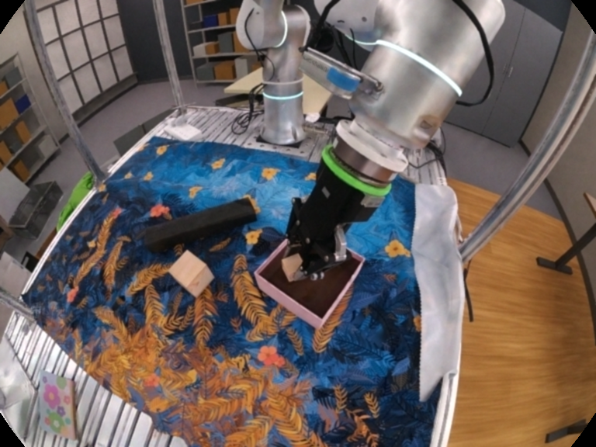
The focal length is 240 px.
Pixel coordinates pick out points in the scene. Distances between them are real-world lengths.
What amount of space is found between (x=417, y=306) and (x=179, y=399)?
1.649 feet

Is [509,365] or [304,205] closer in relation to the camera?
[304,205]

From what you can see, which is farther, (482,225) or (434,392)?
(482,225)

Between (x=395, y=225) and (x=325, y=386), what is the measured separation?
15.61 inches

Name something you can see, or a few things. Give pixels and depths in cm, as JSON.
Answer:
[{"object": "book", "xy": [74, 382], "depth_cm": 29.3}, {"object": "small wooden cube", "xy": [292, 262], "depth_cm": 38.8}, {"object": "long black block", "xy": [154, 240], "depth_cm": 49.1}, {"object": "large wooden block", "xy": [187, 263], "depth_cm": 44.0}]

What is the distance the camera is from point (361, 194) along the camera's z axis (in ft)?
0.83

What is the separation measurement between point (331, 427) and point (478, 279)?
1.47 m

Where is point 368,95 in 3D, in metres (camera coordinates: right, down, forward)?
(0.064, -0.117, 0.195)

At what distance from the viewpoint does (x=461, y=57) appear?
0.451ft

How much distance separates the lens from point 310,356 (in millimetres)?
390

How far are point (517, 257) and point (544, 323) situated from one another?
0.58 metres

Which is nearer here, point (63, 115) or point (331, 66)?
point (331, 66)

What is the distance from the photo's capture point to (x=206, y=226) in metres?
0.53

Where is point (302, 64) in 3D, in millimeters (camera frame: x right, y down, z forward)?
(4, -160, 210)

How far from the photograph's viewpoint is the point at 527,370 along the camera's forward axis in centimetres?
82.5

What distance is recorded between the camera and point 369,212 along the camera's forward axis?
0.27 m

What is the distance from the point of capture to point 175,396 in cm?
32.7

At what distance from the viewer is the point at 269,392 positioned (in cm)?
35.0
